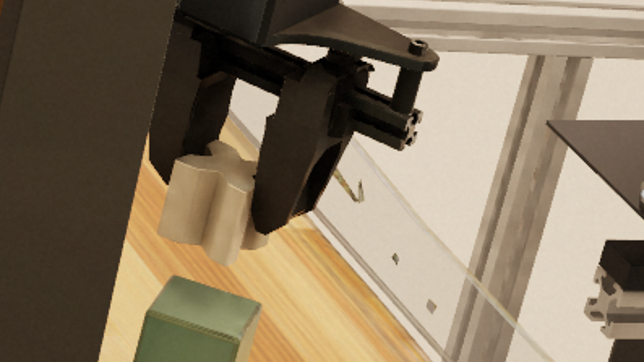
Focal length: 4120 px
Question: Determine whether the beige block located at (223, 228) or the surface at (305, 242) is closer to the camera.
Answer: beige block located at (223, 228)

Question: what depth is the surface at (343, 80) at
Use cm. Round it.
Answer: 116

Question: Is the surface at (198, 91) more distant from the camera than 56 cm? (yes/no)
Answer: Yes.

